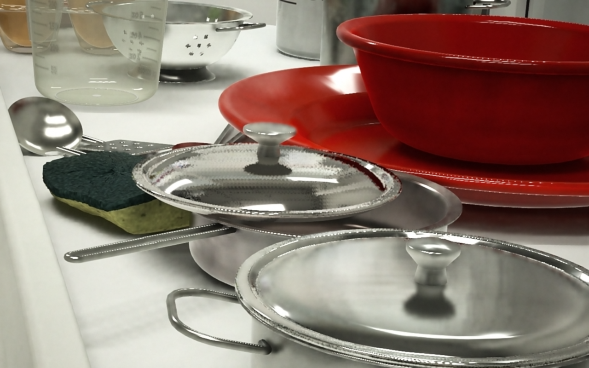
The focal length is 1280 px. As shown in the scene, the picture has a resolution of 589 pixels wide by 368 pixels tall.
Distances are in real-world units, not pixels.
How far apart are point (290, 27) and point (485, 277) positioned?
1.858 feet

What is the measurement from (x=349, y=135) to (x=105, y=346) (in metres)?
0.297

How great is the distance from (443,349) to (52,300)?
0.108 metres

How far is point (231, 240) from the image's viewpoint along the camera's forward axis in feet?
1.382

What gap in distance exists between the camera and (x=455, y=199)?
457mm

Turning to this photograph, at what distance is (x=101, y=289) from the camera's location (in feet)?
1.390

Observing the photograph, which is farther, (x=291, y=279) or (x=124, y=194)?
(x=124, y=194)

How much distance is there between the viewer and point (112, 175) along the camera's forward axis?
1.654 feet

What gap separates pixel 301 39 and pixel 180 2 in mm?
95

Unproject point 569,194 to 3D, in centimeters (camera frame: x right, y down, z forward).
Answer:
(10.6, 0.4, 49.3)

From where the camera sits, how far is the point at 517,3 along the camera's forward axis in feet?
6.588

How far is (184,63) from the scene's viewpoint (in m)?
0.765

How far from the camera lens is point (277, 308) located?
0.313 m

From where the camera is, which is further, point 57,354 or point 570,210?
point 570,210

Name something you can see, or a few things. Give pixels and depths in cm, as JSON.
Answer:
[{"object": "metal bowl", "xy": [185, 19], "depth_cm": 82.8}, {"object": "steel lid", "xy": [197, 187], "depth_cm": 43.0}, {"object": "small steel ladle", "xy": [60, 124], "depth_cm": 61.2}, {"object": "red bowl", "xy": [449, 84], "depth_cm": 56.9}]

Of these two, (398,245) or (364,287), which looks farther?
(398,245)

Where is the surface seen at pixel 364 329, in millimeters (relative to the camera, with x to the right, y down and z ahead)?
(16, 34, 298)

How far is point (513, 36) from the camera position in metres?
0.696
